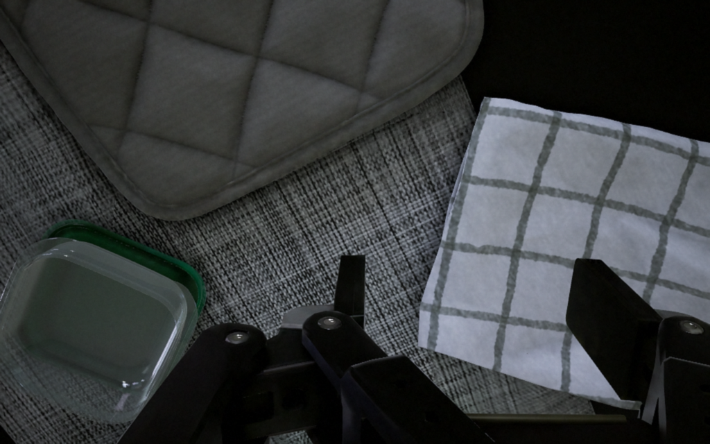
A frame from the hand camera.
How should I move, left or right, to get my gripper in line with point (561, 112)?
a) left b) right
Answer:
b) right
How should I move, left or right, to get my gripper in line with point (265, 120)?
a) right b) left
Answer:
b) left
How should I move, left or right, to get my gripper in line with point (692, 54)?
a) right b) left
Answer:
a) right
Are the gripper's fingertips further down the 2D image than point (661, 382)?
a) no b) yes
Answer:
a) no
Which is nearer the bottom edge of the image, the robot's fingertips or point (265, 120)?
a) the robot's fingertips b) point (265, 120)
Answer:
a) the robot's fingertips
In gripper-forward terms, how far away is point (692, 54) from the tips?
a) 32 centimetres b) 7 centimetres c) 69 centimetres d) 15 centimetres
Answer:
d) 15 centimetres
